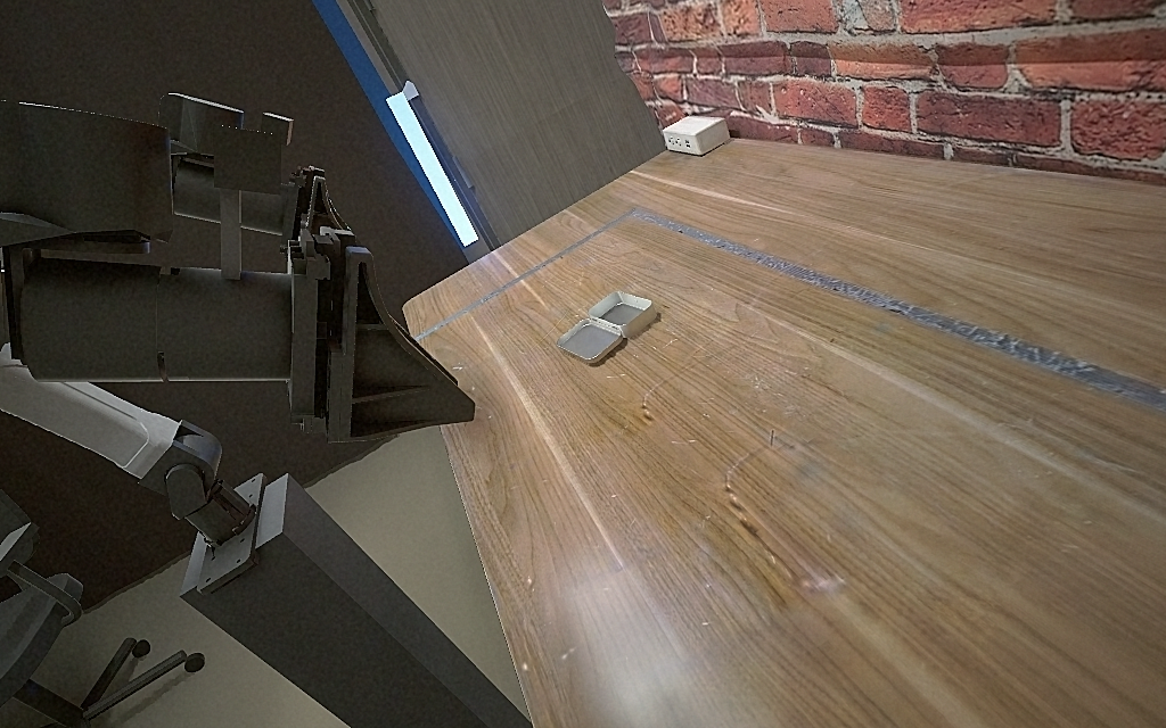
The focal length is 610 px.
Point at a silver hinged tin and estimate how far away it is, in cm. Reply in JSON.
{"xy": [630, 308], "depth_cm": 83.3}
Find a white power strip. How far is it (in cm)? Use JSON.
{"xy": [676, 138], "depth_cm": 124.1}
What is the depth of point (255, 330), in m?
0.296
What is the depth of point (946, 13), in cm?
67.2
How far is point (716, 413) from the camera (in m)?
0.595
